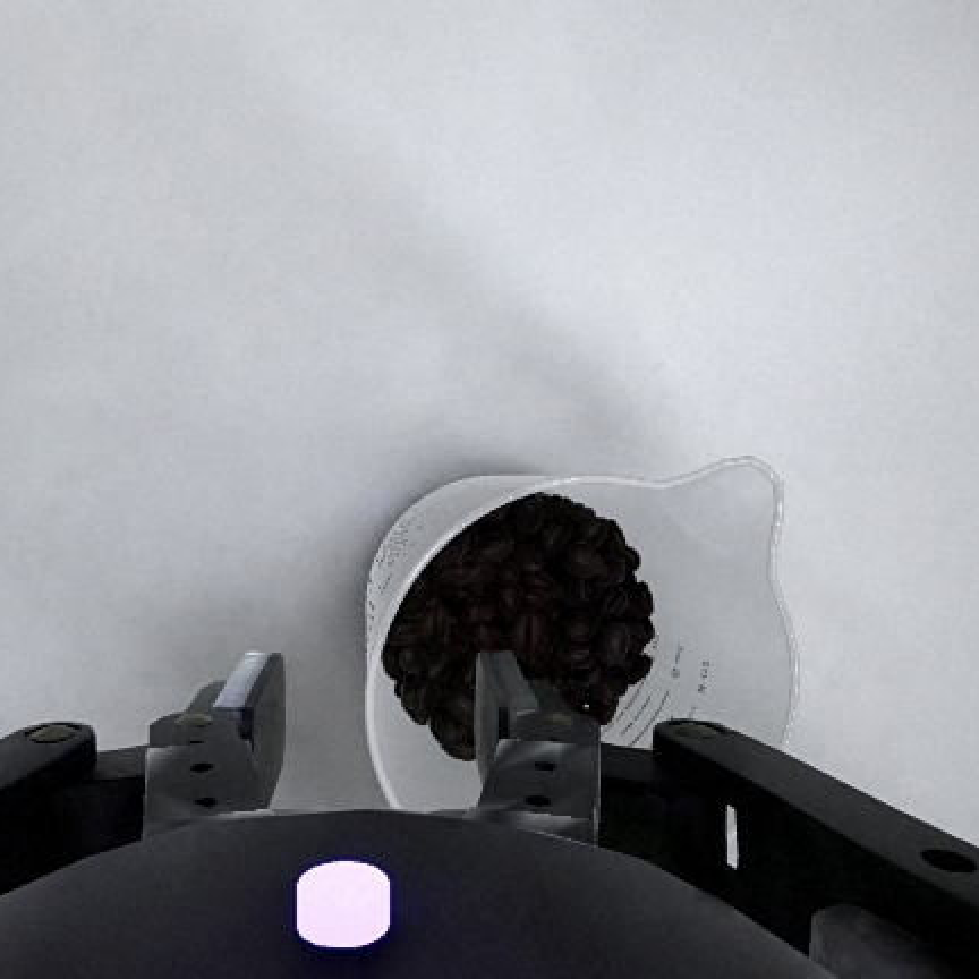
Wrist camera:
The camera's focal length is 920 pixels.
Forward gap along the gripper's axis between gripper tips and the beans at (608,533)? Around 38 millimetres.
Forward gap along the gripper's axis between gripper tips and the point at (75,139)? Around 62 millimetres.
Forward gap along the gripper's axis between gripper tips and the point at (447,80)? Around 73 millimetres.
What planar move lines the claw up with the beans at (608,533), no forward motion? 53 millimetres right and 27 millimetres up.
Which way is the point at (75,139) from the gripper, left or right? Left.
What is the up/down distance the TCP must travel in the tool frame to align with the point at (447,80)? 141 millimetres up.
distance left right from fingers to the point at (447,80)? 17 millimetres right.
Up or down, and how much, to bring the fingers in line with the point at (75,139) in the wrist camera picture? 123 millimetres up.
